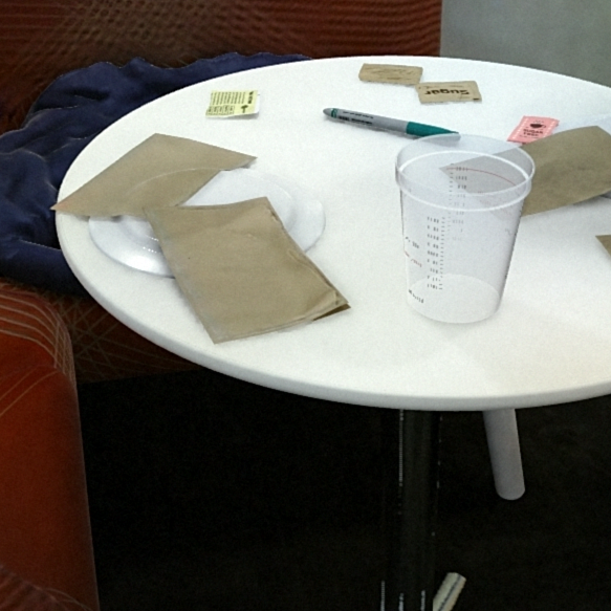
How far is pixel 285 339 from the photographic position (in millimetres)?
857

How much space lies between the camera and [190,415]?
6.481 feet

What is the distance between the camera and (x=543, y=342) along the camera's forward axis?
855 mm

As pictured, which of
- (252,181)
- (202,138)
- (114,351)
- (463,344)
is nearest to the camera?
(463,344)

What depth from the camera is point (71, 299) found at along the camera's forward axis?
4.734ft

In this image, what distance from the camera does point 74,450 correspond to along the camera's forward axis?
1.232 metres

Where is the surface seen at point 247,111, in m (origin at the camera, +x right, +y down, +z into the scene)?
(-0.054, -0.183, 1.176)

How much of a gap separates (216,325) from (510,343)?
20.3 centimetres

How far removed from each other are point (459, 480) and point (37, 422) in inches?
31.26

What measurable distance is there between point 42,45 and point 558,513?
996mm

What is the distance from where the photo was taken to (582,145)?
1.089m

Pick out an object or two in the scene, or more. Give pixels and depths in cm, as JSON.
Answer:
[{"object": "clear cup", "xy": [475, 182], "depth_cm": 89.2}, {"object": "brown napkin", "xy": [150, 177], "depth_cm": 104.8}, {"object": "brown sugar packet", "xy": [390, 72], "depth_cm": 125.9}, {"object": "pen", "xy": [361, 115], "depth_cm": 115.4}]

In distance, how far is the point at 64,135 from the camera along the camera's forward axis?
1.689 metres

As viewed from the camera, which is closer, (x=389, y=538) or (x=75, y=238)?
(x=75, y=238)

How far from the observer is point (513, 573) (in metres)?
1.669

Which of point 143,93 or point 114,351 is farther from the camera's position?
point 143,93

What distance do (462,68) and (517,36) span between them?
87.2cm

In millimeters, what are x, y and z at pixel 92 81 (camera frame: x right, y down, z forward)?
(-304, -320, 1782)
